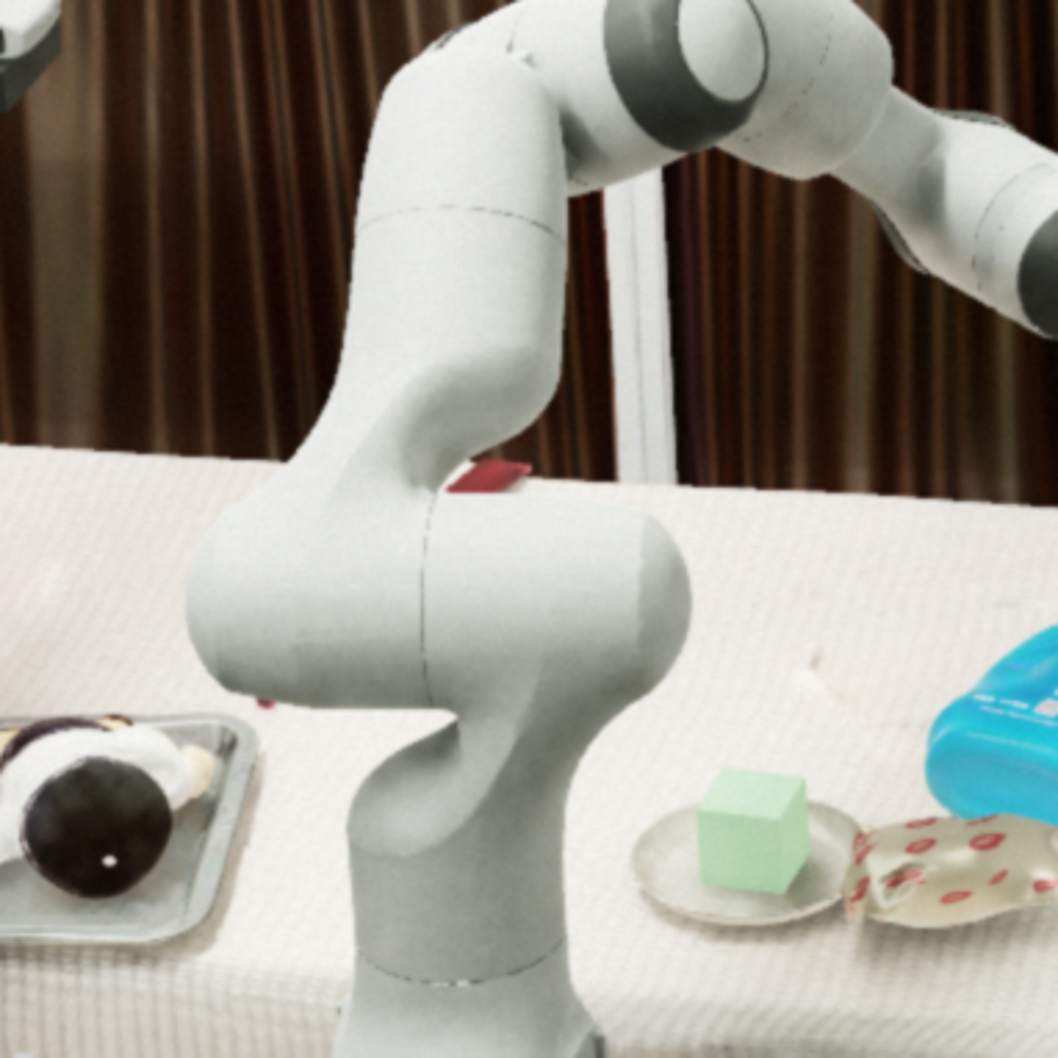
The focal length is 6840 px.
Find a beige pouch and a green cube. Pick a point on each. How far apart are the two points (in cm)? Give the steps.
Beige pouch: pixel (995, 865), depth ≈ 380.4 cm
Green cube: pixel (765, 840), depth ≈ 386.5 cm
Gap across the image ≈ 13.0 cm
Depth gap = 386.5 − 380.4 = 6.1 cm
Total distance = √(gap across the image² + depth gap²) = √(13.0² + 6.1²) = 14.4 cm
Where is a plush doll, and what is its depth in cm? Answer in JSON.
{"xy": [114, 823], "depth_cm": 386.7}
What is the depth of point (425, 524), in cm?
344.0
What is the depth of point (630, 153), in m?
3.605
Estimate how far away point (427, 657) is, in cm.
342.9
